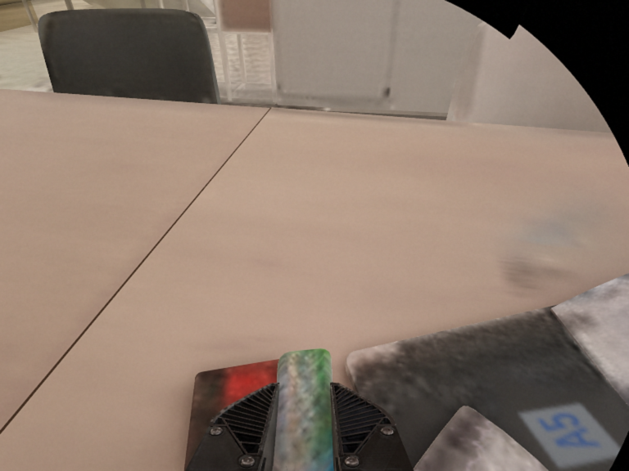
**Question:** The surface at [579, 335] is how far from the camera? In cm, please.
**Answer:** about 28 cm

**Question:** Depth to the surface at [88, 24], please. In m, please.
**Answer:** about 1.06 m

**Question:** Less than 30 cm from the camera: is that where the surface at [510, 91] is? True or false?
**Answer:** false

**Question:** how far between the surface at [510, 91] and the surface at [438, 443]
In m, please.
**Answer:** about 0.75 m

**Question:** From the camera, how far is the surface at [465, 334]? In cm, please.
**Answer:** about 29 cm

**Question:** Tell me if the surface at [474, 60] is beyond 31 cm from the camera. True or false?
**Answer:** true

